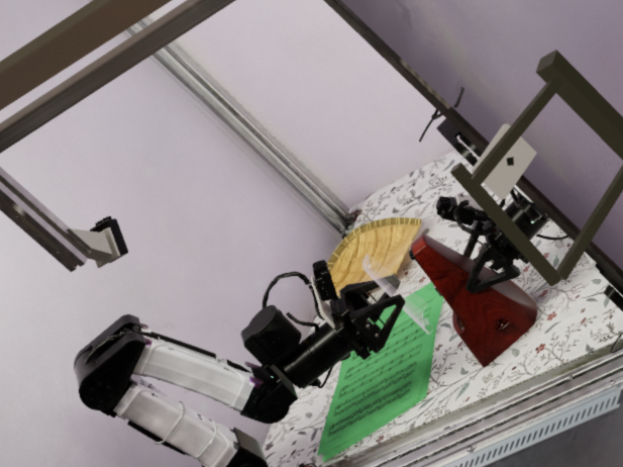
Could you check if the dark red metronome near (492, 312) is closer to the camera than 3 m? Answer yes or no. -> No
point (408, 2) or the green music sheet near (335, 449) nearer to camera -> Looks like point (408, 2).
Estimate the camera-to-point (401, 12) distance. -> Roughly 3.35 m.
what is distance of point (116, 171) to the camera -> Depth: 4.74 m.
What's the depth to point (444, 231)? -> 4.69 m or so.
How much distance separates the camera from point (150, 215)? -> 4.75 m.
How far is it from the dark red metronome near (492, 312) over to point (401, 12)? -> About 0.97 m apart.
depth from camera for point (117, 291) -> 4.64 m from the camera.
